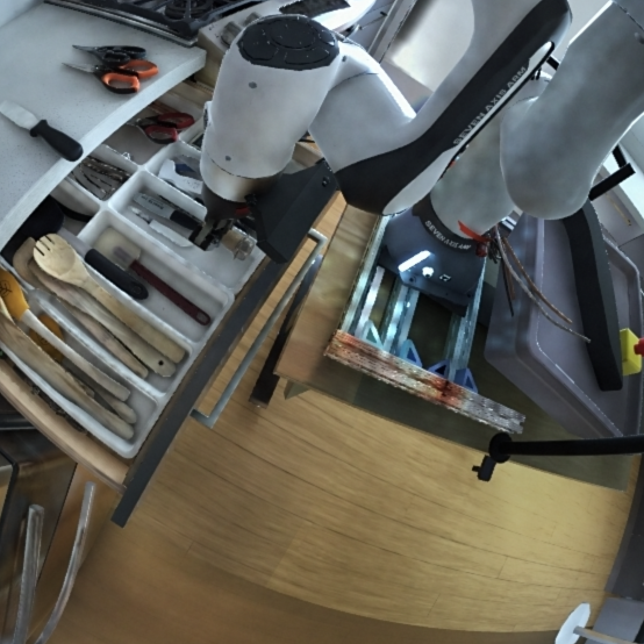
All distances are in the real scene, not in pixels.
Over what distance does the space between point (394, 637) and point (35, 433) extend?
1.641 metres

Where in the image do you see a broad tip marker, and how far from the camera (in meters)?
(174, 217), 0.530 meters

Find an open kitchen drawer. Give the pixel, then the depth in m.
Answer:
(86, 449), 0.378 m

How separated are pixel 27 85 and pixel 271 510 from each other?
4.619ft

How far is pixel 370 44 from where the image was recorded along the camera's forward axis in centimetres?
147.5

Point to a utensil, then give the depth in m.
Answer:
(23, 313), 0.382 m

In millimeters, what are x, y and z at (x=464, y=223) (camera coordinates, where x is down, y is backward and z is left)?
(-141, -457, -206)

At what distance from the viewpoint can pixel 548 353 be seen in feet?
1.532

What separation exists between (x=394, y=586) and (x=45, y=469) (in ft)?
4.664

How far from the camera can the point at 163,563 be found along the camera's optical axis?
96.2 centimetres

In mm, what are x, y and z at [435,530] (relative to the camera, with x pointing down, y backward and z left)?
(936, -1296, -498)

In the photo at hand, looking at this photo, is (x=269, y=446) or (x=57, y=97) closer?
(x=57, y=97)

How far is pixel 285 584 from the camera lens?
106.8 centimetres

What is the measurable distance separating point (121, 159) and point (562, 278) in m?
0.831

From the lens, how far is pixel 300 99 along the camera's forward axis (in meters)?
0.204

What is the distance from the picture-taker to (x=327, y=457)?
49.43 inches

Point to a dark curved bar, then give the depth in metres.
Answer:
[592,306], 0.473 metres

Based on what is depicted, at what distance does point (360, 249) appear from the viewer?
0.643 m

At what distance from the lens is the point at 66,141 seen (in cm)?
34.4

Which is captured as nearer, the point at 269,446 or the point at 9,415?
the point at 9,415

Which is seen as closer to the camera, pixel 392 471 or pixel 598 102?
pixel 598 102
